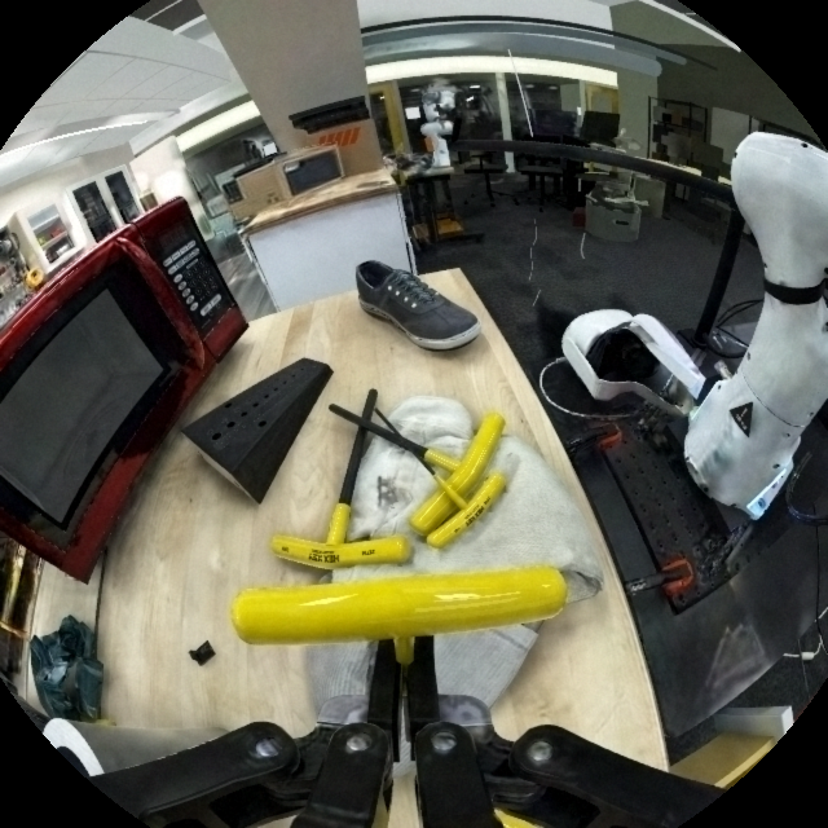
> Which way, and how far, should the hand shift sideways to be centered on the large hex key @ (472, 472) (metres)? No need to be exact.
Right by 0.05 m
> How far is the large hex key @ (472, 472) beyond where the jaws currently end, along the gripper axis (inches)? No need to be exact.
About 7 in
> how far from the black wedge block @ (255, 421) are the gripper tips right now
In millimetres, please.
About 321 mm
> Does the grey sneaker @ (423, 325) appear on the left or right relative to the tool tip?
Right
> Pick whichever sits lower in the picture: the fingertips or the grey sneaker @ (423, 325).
The fingertips
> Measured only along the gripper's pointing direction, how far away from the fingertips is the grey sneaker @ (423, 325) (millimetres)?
About 337 mm
